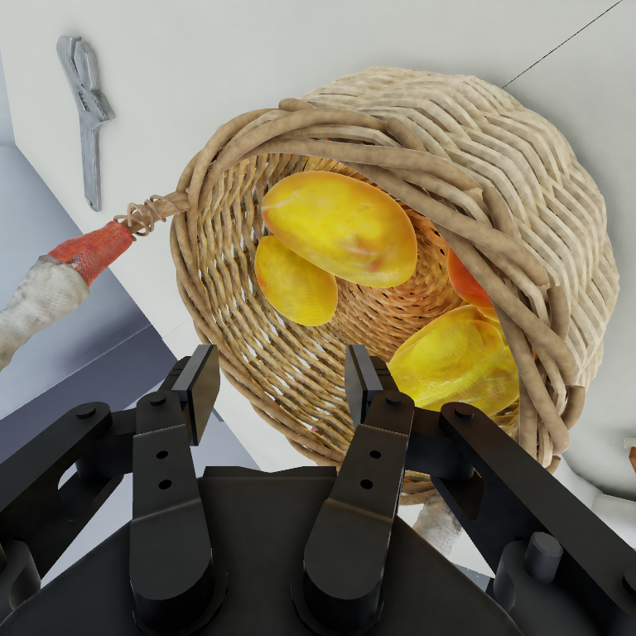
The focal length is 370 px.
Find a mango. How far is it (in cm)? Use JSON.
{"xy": [360, 227], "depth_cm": 18.0}
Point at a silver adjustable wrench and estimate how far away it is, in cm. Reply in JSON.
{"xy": [69, 48], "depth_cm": 33.4}
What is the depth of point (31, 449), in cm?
9.0
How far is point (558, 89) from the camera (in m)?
0.14
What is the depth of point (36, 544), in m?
0.08
